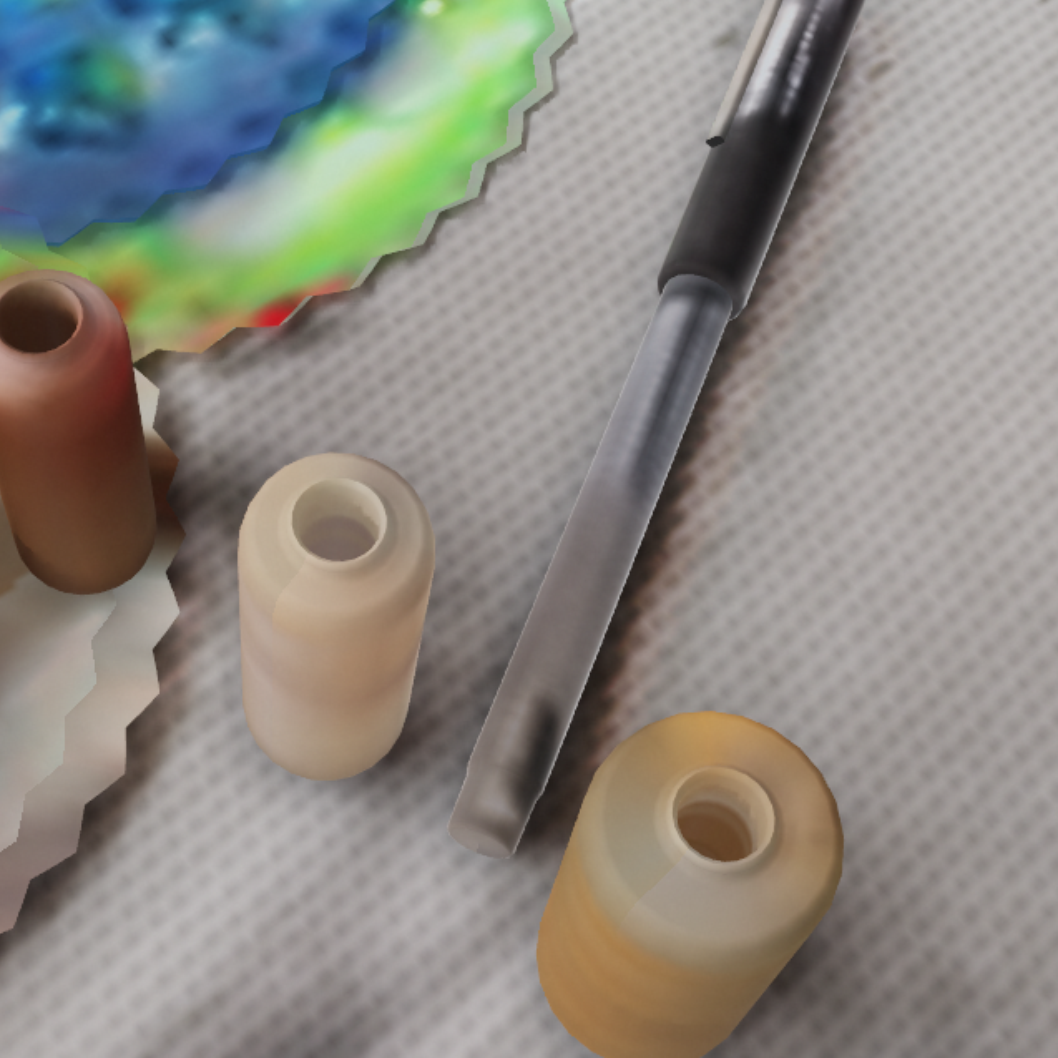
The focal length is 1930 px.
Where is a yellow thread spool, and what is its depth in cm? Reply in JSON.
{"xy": [666, 837], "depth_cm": 18.6}
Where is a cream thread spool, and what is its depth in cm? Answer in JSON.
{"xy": [347, 585], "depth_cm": 19.8}
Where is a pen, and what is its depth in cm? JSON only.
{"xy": [495, 813], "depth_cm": 23.5}
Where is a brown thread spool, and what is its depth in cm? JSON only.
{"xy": [44, 342], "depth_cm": 22.4}
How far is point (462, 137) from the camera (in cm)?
29.2
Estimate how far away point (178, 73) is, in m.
0.29
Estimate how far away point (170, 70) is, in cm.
29.6
